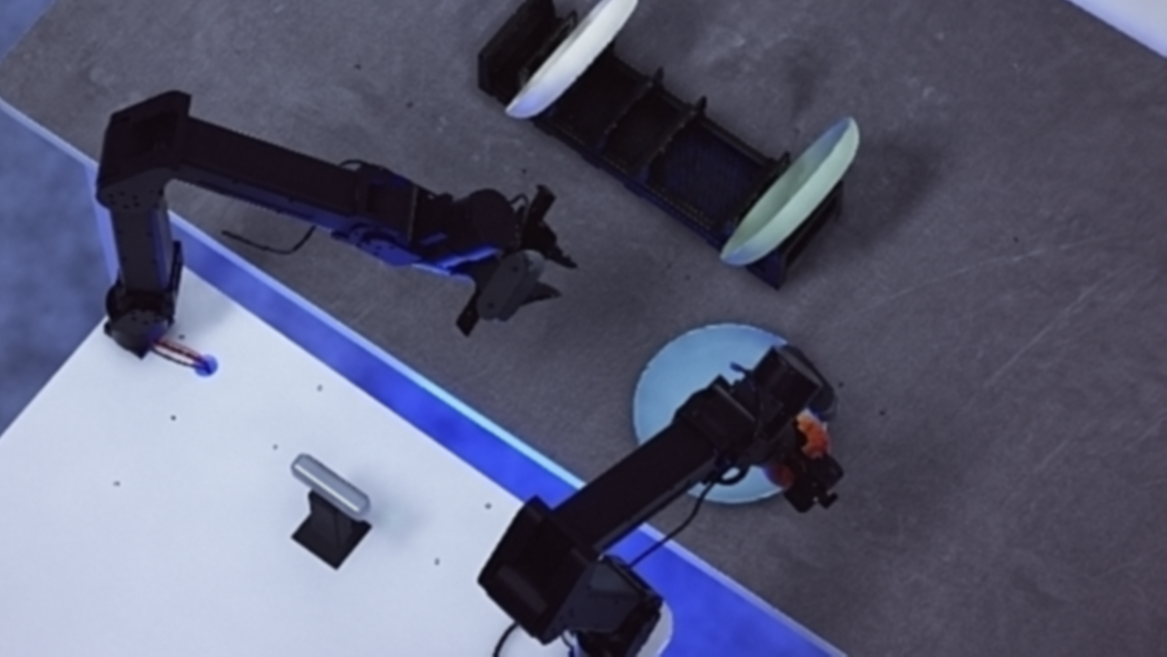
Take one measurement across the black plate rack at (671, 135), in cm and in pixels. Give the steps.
Physical size ~ 11.5 cm
Edges: (627, 188), (685, 102)
Size in pixels = sqrt((685 - 627)**2 + (188 - 102)**2) = 104 px
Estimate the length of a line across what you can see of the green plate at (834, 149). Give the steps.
Physical size ~ 18.9 cm
Edges: (728, 261), (858, 131)
Size in pixels = sqrt((858 - 728)**2 + (261 - 131)**2) = 184 px
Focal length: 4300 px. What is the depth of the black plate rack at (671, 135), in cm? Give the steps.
Depth = focal length * physical size / size in pixels = 4300 * 11.5 / 104 = 475.5 cm
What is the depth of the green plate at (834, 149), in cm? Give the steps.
Depth = focal length * physical size / size in pixels = 4300 * 18.9 / 184 = 441.7 cm
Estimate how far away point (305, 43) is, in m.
4.66
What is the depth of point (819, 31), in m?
4.64
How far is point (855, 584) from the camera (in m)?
4.34
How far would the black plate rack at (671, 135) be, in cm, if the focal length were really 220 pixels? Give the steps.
Depth = focal length * physical size / size in pixels = 220 * 11.5 / 104 = 24.3 cm
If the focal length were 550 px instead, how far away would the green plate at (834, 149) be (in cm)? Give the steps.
Depth = focal length * physical size / size in pixels = 550 * 18.9 / 184 = 56.5 cm
